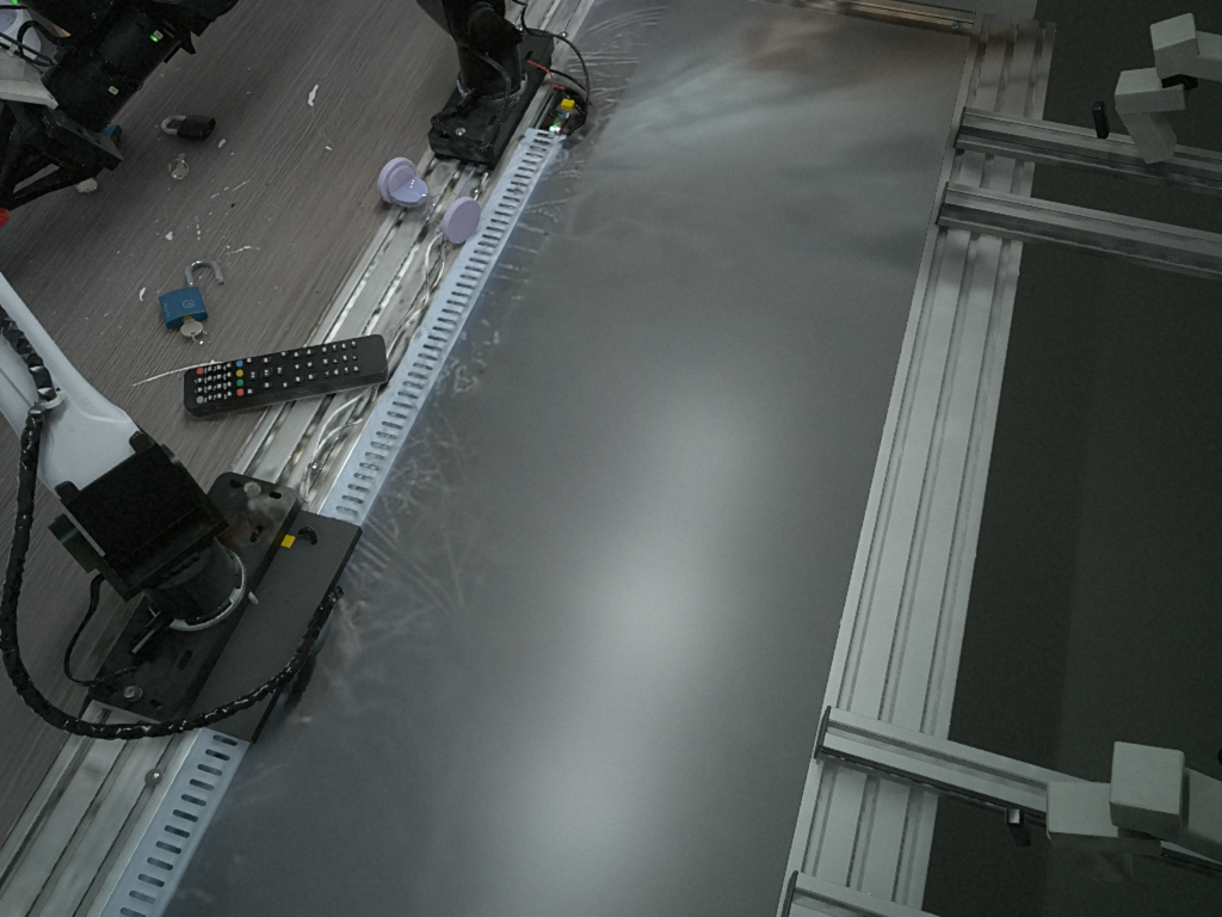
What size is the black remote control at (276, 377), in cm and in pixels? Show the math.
True size ≈ 17.4 cm
Edge pixels: (183, 395), (386, 357)
Apparent size = sqrt((386 - 183)^2 + (395 - 357)^2) = 207 px
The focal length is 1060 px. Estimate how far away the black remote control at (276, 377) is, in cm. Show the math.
Distance = focal length * true size / apparent size = 1060 * 17.4 / 207 = 89.1 cm
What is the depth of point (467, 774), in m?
0.74
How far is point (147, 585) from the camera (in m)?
0.72
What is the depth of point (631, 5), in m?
1.23
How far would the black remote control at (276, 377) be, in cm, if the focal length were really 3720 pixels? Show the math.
Distance = focal length * true size / apparent size = 3720 * 17.4 / 207 = 312.7 cm
